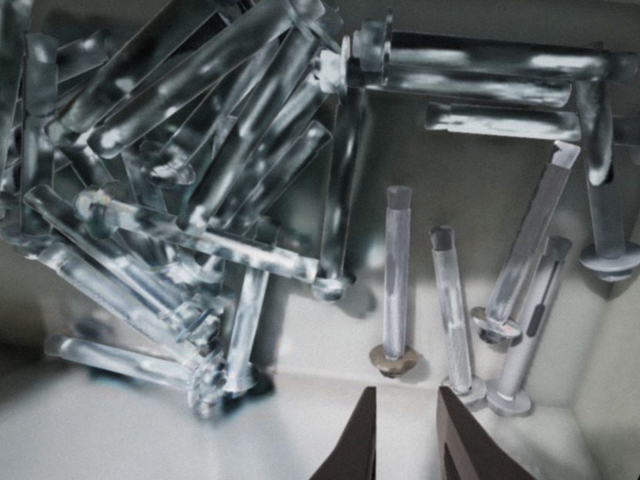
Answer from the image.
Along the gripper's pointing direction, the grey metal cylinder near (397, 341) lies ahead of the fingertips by 2.1 inches.
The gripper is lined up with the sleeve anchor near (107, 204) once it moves 4.0 inches left and 1.9 inches up.
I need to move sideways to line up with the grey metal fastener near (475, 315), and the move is 1.3 inches right.
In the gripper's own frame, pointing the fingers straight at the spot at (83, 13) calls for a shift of 4.7 inches left and 4.3 inches up.
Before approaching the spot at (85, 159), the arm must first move 4.8 inches left and 2.3 inches up.
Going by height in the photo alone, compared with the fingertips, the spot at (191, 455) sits lower.
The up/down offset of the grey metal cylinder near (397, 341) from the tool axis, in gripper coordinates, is 0.7 inches down.
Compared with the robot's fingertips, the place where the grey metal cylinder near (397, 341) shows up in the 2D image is higher.
